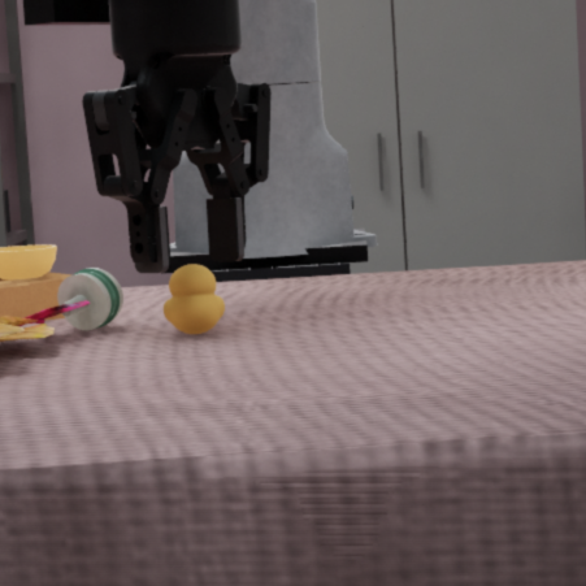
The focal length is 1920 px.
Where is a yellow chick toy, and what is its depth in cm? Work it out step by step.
Pixel: (186, 289)
Edge pixels: (194, 264), (194, 333)
Apparent span = 333 - 264 = 69 px
Physical span ≈ 4.1 cm
Distance from the camera = focal length × physical span / apparent span = 1920 × 4.1 / 69 = 114.1 cm
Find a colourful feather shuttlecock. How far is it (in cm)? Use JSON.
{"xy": [98, 298], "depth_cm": 116.4}
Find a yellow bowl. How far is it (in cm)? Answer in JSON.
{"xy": [29, 261], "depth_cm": 126.0}
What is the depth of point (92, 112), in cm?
106.4
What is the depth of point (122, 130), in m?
1.058
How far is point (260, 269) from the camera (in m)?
1.566
